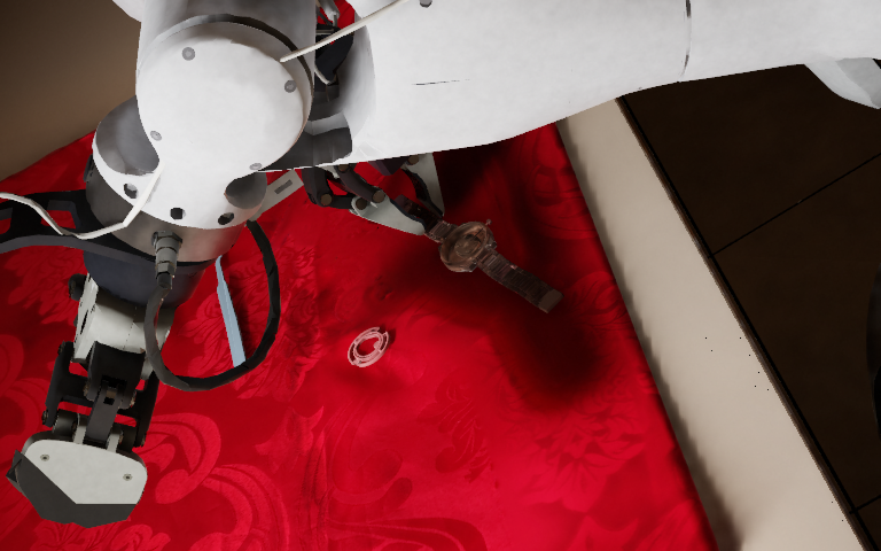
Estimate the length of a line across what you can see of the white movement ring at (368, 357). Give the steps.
Actual size ~ 2.7 cm
Opposite edges: (352, 363), (381, 334)
Apparent size = sqrt((381 - 352)**2 + (363 - 334)**2) = 41 px
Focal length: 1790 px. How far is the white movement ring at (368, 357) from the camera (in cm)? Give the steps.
Depth = focal length * actual size / apparent size = 1790 * 2.7 / 41 = 117.9 cm
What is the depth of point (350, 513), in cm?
105.7
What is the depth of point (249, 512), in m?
1.109
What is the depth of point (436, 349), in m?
1.115
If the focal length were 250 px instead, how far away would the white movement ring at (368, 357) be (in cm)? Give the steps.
Depth = focal length * actual size / apparent size = 250 * 2.7 / 41 = 16.5 cm
